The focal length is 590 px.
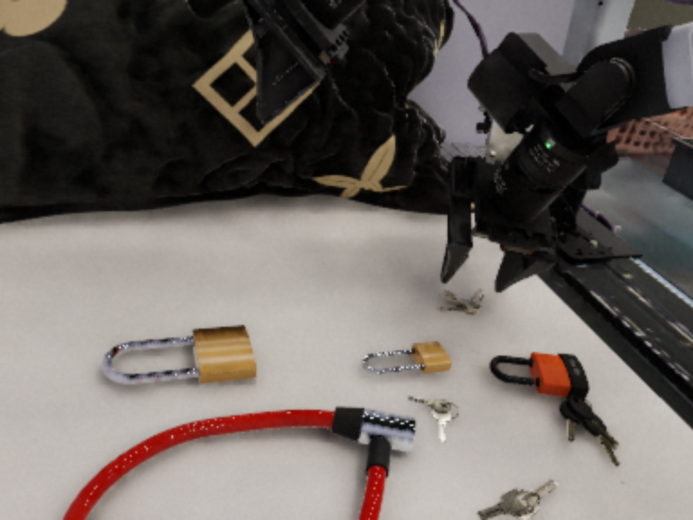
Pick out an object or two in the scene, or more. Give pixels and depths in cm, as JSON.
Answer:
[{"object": "small silver keys", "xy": [444, 417], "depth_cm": 47.9}, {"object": "orange padlock", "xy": [558, 372], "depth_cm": 52.3}, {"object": "red cable lock", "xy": [388, 432], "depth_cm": 43.2}, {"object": "small brass padlock", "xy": [426, 356], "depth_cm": 52.5}, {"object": "large brass padlock", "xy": [215, 343], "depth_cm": 49.2}]

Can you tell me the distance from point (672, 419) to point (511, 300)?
0.639ft

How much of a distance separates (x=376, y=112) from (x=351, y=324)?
28.9 centimetres

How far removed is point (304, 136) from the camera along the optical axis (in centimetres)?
71.6

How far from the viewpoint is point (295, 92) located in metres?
0.54

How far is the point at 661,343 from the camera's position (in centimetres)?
62.0

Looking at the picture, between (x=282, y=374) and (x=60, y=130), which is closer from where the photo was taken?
(x=282, y=374)

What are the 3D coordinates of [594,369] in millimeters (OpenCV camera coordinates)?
(240, 106, 569)

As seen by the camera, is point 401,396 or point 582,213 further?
point 582,213

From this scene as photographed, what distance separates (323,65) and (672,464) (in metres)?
0.46

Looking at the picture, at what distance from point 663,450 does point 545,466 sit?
0.11 m

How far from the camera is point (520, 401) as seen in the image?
514mm

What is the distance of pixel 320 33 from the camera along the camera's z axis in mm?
495

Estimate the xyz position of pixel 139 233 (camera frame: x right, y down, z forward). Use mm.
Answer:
(-228, -29, 656)

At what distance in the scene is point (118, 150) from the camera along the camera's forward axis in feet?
2.06

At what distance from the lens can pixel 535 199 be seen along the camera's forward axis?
522 mm

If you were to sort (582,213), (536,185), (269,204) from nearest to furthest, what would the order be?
(536,185)
(269,204)
(582,213)

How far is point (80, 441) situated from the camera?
41.3 centimetres
